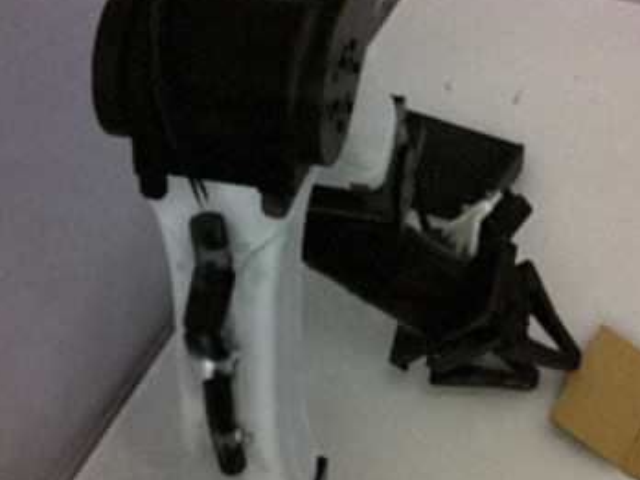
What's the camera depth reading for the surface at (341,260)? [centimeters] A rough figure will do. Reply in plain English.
As far as I can tell, the surface at (341,260) is 79 centimeters from the camera.
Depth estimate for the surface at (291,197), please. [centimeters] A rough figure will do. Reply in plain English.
The camera is separated from the surface at (291,197) by 50 centimeters.
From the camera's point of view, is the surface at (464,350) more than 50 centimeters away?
yes
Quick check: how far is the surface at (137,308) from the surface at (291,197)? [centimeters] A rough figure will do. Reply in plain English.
The straight-line distance between the surface at (137,308) and the surface at (291,197) is 43 centimeters.
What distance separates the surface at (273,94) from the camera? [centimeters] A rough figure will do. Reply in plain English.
The picture puts the surface at (273,94) at a depth of 47 centimeters.
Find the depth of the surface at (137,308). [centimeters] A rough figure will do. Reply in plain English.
From where the picture was taken, the surface at (137,308) is about 91 centimeters away.
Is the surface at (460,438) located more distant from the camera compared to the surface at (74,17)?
yes
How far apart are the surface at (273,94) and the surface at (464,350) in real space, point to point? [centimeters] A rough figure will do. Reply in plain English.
The surface at (273,94) and the surface at (464,350) sit about 39 centimeters from each other.
